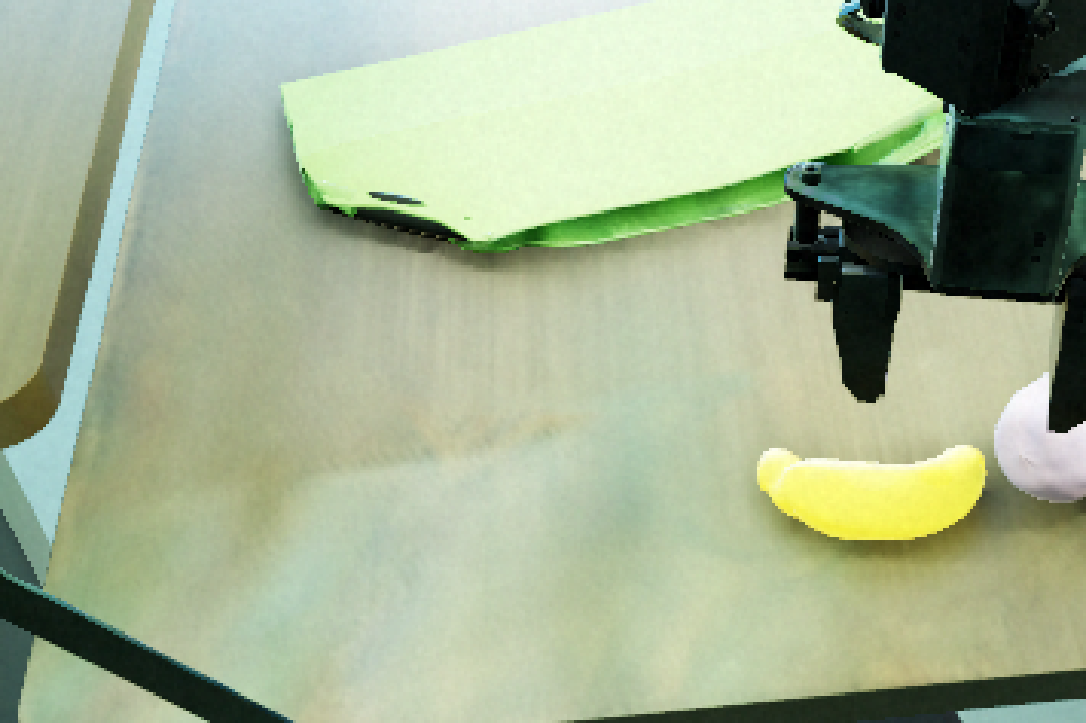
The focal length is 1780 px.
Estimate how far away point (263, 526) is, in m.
0.55
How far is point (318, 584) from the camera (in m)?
0.53
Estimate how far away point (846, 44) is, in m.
0.67
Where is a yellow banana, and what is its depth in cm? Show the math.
Position in the image: (809, 492)
Opposite edges: (769, 495), (981, 491)
Size in the image = sqrt((981 - 769)^2 + (495 - 491)^2) = 212 px
Physical size: about 6.3 cm
Depth = focal length * physical size / size in the image = 1780 * 6.3 / 212 = 52.9 cm
